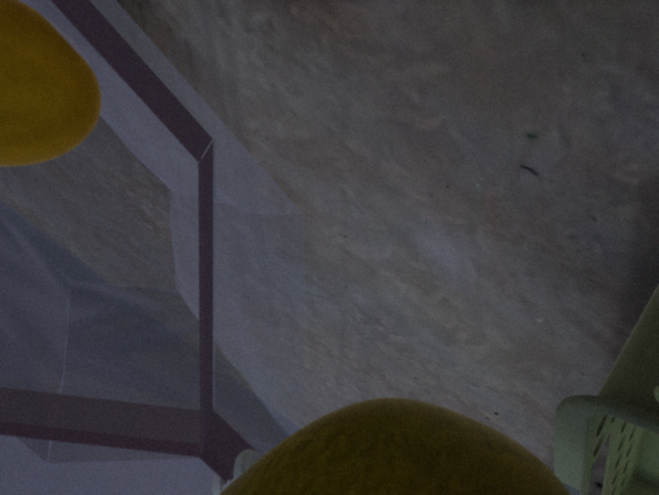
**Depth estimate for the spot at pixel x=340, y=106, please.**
31 cm

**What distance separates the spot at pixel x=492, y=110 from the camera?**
26 cm

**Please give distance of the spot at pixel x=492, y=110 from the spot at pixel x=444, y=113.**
2 cm

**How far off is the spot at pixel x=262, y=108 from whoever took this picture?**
34 cm

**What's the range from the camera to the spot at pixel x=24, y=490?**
65 cm

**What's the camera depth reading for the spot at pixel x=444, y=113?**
28 cm

